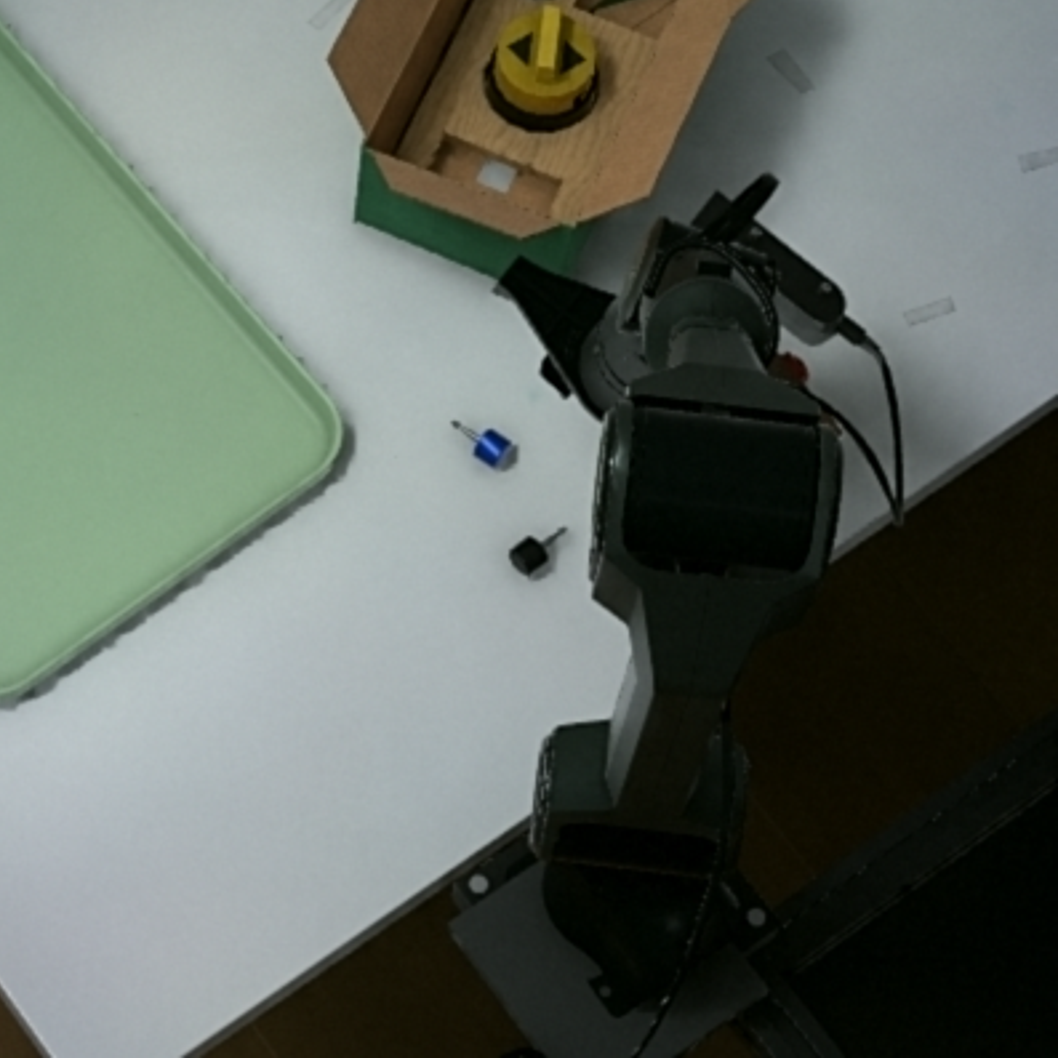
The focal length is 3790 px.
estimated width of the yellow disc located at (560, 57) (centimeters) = 6
